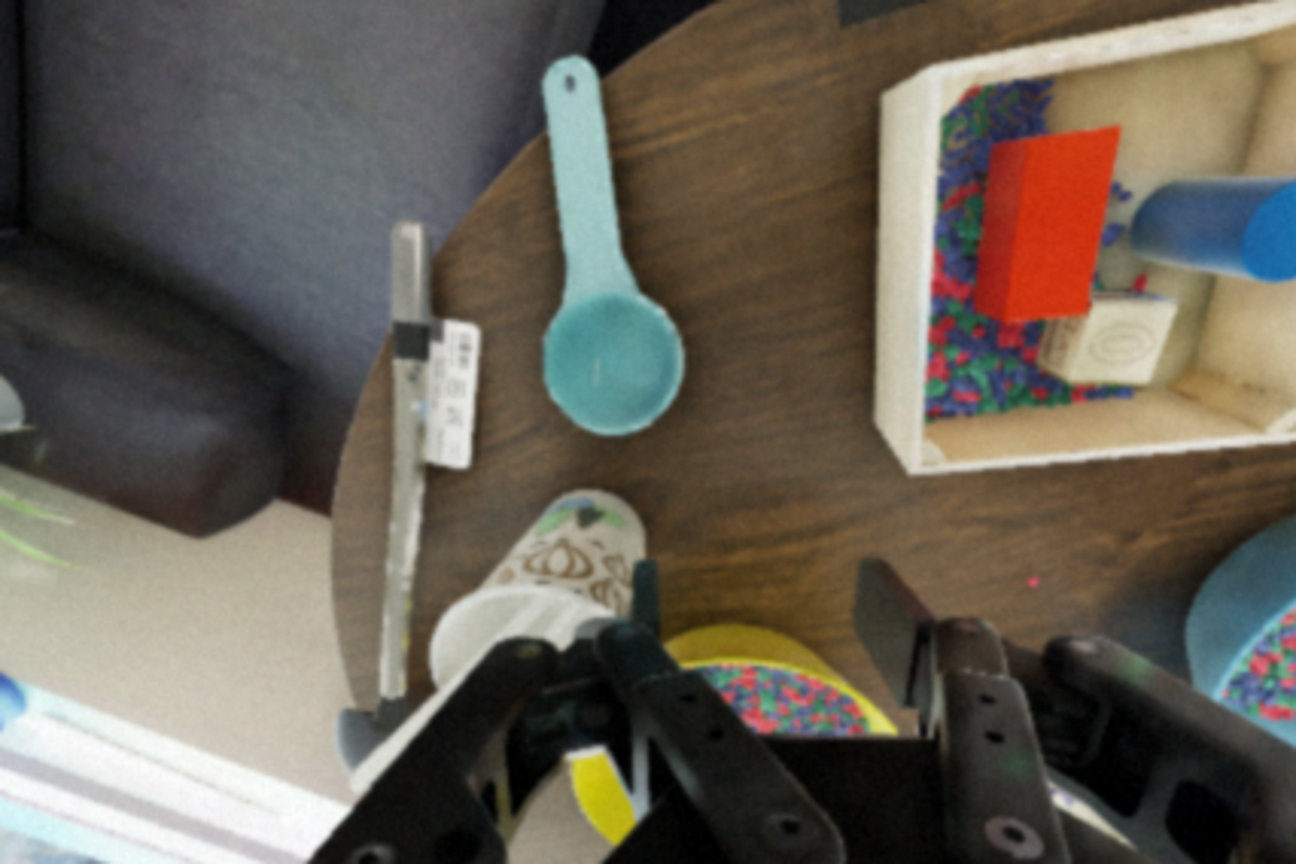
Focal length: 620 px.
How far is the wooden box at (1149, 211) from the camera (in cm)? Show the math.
Real size ~ 13.6 cm
Edge pixels: (1133, 27), (1171, 452)
Size in pixels = sqrt((1171 - 1133)**2 + (452 - 27)**2) = 427 px
Distance from the camera = focal length * real size / size in pixels = 620 * 13.6 / 427 = 19.7 cm
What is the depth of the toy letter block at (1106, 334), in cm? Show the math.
Real size ~ 3.6 cm
Edge pixels: (1094, 385), (1117, 289)
Size in pixels = sqrt((1117 - 1094)**2 + (385 - 289)**2) = 99 px
Distance from the camera = focal length * real size / size in pixels = 620 * 3.6 / 99 = 22.5 cm
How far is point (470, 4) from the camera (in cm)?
75.5
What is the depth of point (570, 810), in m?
0.451
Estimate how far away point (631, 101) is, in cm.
24.3
